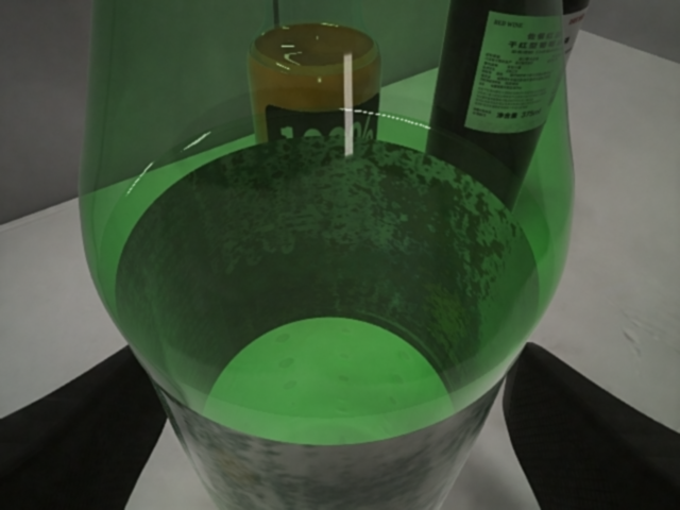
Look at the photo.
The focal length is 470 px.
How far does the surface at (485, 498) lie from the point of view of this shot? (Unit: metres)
0.193
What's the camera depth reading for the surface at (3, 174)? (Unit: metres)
0.289
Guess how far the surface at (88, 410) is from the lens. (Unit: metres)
0.087
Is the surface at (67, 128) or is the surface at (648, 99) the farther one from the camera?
surface at (648, 99)
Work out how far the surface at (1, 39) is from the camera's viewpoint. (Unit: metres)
0.250
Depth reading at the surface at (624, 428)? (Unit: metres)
0.082
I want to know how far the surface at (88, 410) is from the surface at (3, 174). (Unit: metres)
0.269
